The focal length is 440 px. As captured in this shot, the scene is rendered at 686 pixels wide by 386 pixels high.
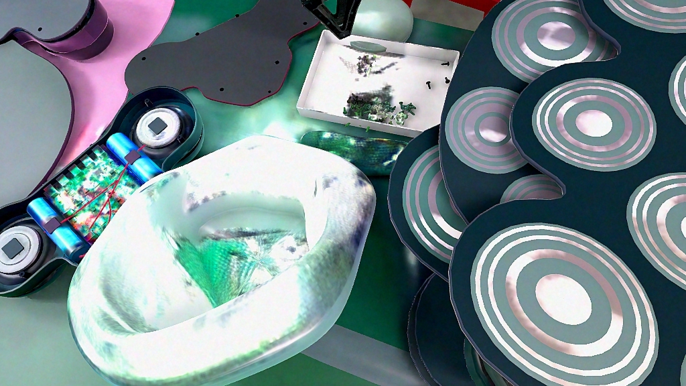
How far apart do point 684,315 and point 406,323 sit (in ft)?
0.688

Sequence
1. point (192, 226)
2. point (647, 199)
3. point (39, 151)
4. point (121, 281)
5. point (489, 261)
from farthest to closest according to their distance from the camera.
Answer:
point (39, 151)
point (192, 226)
point (121, 281)
point (647, 199)
point (489, 261)

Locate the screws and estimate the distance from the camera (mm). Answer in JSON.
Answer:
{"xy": [358, 107], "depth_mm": 492}

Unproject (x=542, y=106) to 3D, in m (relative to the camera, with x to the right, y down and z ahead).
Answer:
(0.154, -0.067, 0.334)

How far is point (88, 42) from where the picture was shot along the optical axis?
52.0 centimetres

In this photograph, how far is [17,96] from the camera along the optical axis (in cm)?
49.6

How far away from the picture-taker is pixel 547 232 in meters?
0.282

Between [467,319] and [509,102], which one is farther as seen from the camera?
[509,102]

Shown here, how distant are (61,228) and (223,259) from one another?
15.3cm

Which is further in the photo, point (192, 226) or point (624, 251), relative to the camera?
point (192, 226)

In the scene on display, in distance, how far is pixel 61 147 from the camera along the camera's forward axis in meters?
0.481

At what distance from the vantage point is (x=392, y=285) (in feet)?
1.362

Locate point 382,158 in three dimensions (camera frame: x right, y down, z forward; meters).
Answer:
(0.041, -0.036, 0.460)

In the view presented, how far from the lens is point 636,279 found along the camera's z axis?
26.3 cm

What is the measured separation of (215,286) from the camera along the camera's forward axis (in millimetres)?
421

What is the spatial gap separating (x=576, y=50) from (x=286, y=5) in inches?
13.93

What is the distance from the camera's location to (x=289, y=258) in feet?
1.407

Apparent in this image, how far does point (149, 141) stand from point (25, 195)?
0.484 feet
